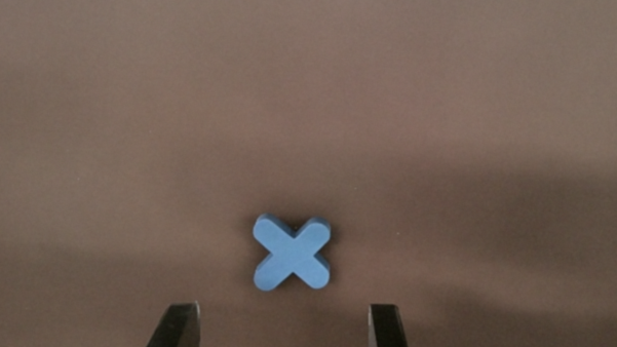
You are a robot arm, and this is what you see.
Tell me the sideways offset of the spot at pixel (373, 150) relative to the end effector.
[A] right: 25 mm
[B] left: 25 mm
[A] right: 25 mm
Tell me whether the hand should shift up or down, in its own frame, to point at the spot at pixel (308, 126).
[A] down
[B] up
[B] up
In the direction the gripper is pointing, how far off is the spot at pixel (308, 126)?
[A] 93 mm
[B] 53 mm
[B] 53 mm
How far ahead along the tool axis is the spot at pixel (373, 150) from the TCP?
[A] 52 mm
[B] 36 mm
[A] 52 mm
